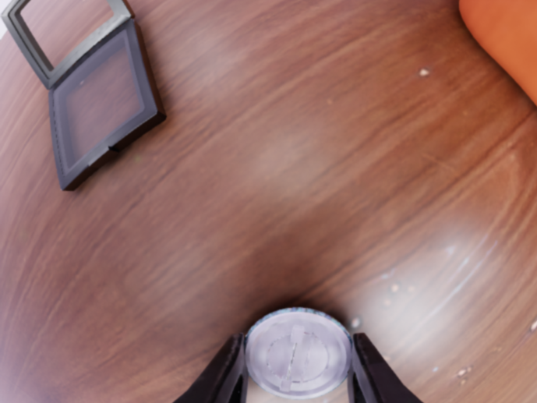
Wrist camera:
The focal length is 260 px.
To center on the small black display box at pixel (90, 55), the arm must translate left.
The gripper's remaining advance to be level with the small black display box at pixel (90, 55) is 2.2 in.
